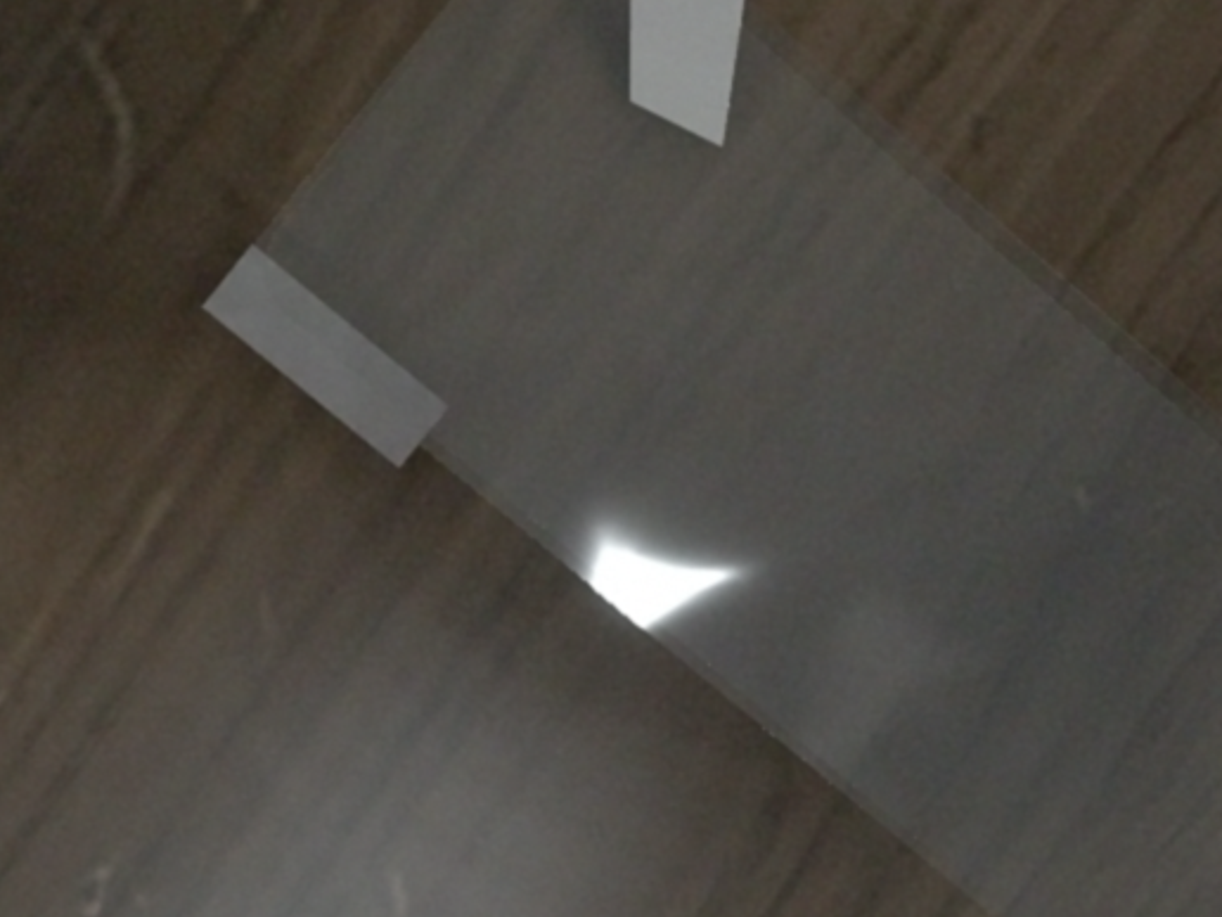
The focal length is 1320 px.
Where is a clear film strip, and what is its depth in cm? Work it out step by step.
Location: (1024, 581)
Opposite edges: (734, 684), (1067, 282)
Apparent size = √((1067 - 734)² + (684 - 282)²) = 522 px
Actual size ≈ 6.0 cm
Distance = focal length · actual size / apparent size = 1320 · 6.0 / 522 = 15.2 cm
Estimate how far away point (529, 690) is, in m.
0.155
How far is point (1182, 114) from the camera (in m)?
0.154
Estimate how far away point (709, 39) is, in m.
0.130
